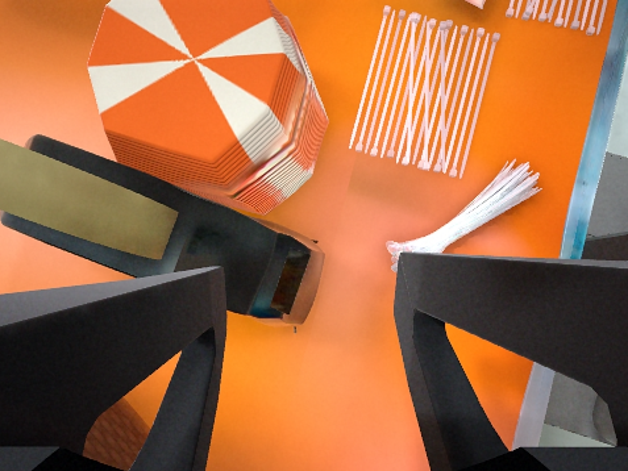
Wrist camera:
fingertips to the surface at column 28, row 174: 14.0 cm
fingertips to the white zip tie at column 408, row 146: 22.3 cm
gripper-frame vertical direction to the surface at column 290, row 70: up
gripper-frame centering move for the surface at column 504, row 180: right: 12.6 cm / down: 2.3 cm
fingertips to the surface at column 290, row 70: 16.1 cm
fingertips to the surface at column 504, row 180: 23.0 cm
